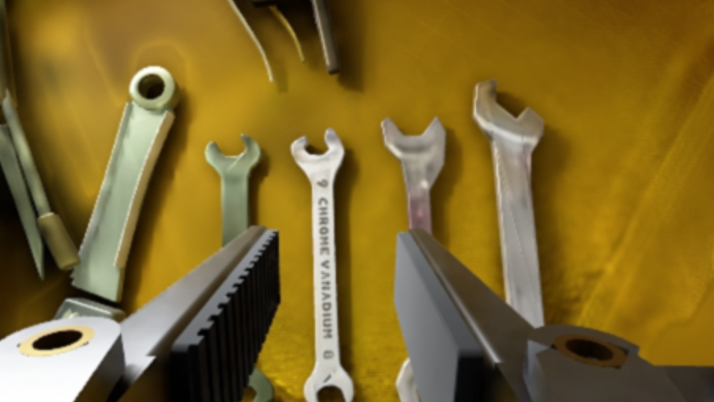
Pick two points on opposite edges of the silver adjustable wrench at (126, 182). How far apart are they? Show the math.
Real span ≈ 10.1 cm
Opposite edges: (94, 292), (160, 67)
Apparent span = √((160 - 94)² + (292 - 67)²) = 234 px
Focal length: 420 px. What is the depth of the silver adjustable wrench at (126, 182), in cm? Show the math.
Depth = focal length · real span / apparent span = 420 · 10.1 / 234 = 18.1 cm
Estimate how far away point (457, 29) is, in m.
0.195
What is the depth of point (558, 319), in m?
0.178
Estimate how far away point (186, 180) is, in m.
0.186
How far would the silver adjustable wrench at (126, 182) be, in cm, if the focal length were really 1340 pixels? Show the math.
Depth = focal length · real span / apparent span = 1340 · 10.1 / 234 = 57.8 cm
